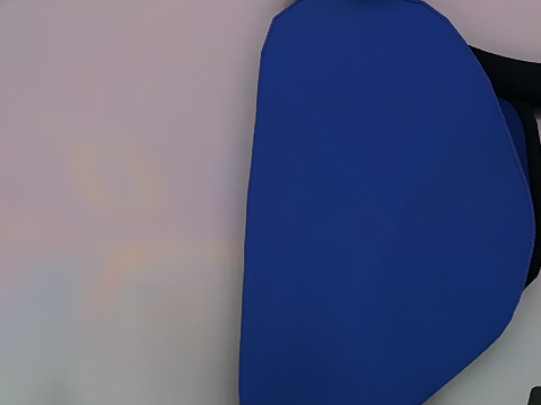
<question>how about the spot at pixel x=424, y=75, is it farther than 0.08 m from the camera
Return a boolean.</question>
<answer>True</answer>
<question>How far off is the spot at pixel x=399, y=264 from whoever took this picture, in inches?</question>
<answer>Approx. 5.9 in</answer>
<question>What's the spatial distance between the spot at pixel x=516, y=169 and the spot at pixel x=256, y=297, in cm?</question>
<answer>Approx. 8.0 cm</answer>
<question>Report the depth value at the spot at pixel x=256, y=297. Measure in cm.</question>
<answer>Approx. 15.9 cm</answer>
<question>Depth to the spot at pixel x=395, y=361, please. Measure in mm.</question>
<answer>Approx. 151 mm</answer>
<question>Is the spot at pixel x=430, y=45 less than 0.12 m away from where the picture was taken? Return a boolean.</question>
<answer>False</answer>
